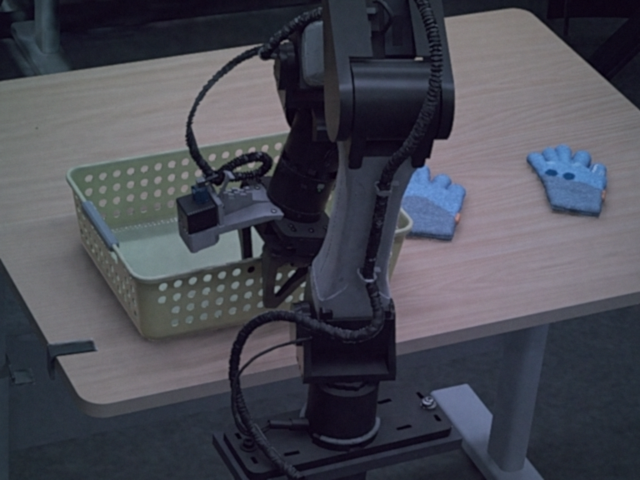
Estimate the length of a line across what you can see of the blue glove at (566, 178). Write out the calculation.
Actual span ≈ 7.7 cm
Edges: (536, 173), (606, 186)
Span in the image = √((606 − 536)² + (186 − 173)²) = 71 px
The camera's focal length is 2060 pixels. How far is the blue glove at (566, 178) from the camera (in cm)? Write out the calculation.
Distance = focal length × actual span / span in the image = 2060 × 7.7 / 71 = 223.4 cm
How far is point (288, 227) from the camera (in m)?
1.882
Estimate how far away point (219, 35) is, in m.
3.810
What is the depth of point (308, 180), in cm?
187.3
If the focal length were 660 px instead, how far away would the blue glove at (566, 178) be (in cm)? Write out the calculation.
Distance = focal length × actual span / span in the image = 660 × 7.7 / 71 = 71.6 cm
